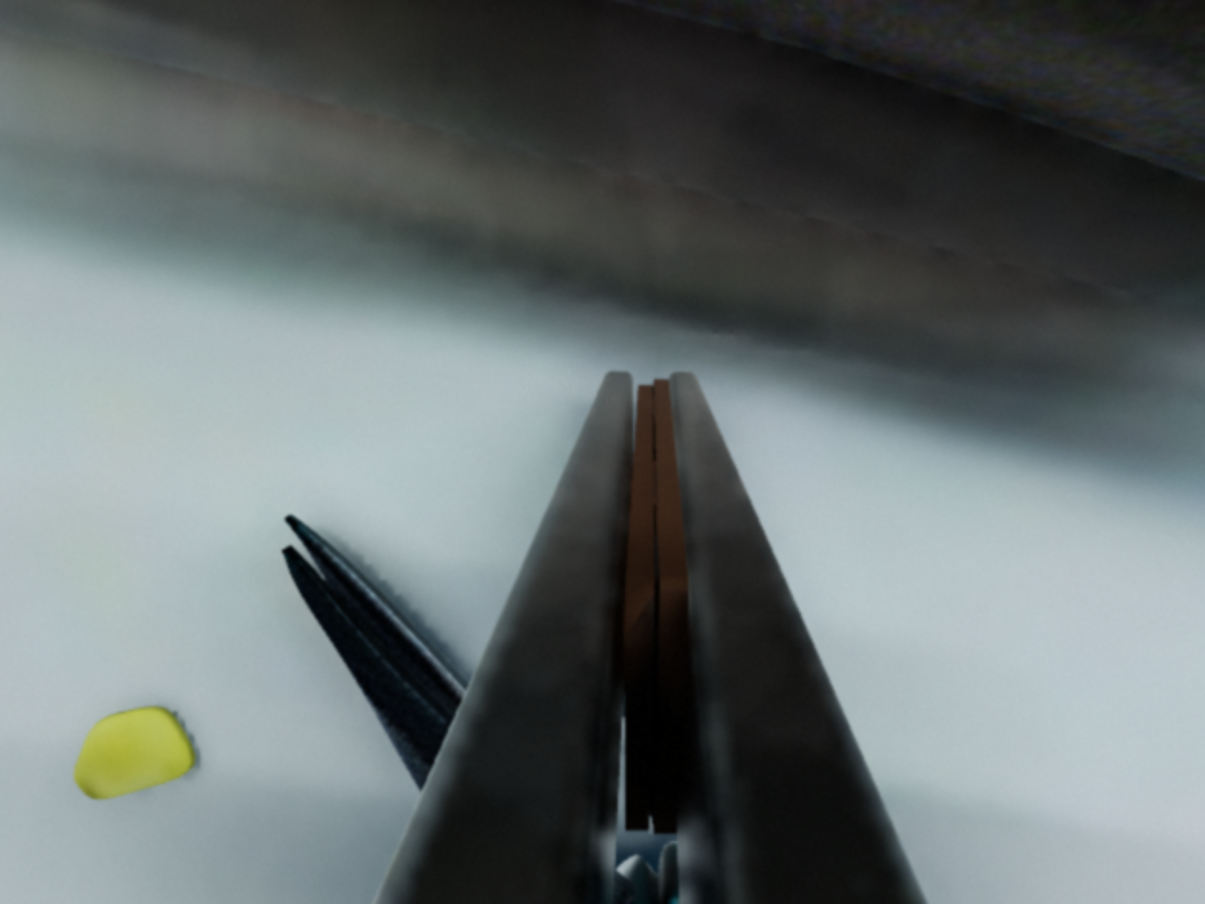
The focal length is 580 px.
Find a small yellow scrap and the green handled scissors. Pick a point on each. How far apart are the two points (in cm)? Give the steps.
Small yellow scrap: at (109, 756), depth ≈ 10.0 cm
Green handled scissors: at (380, 643), depth ≈ 9.3 cm
Offset across the image ≈ 5.4 cm
Depth offset = 10.0 - 9.3 = 0.7 cm
Distance = sqrt(offset across the image^2 + depth offset^2) = sqrt(5.4^2 + 0.7^2) = 5.4 cm
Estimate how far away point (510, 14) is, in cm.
8.6
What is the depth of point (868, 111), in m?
0.09
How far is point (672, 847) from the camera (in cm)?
10.2
